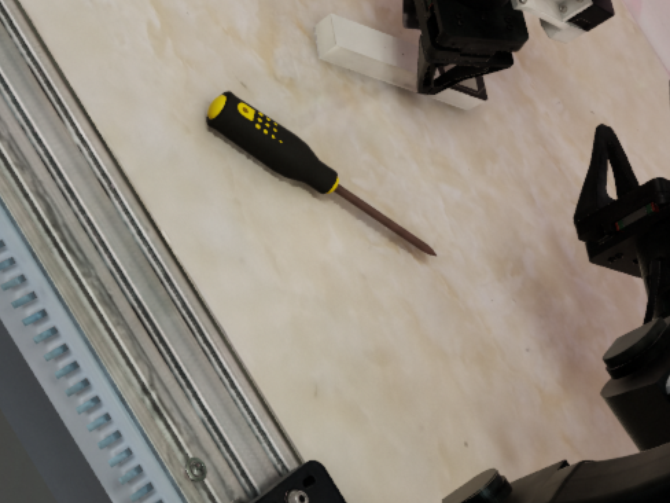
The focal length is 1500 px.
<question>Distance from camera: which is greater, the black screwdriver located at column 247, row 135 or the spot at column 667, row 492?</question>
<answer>The black screwdriver located at column 247, row 135, I'd say.</answer>
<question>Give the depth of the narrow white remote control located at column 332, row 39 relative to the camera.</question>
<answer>42.1 inches from the camera.</answer>
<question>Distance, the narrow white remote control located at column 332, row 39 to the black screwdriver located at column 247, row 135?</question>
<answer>It's about 5.6 inches.</answer>
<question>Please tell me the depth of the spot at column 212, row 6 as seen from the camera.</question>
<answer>40.3 inches or so.</answer>
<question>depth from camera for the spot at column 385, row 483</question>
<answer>Its depth is about 37.0 inches.</answer>
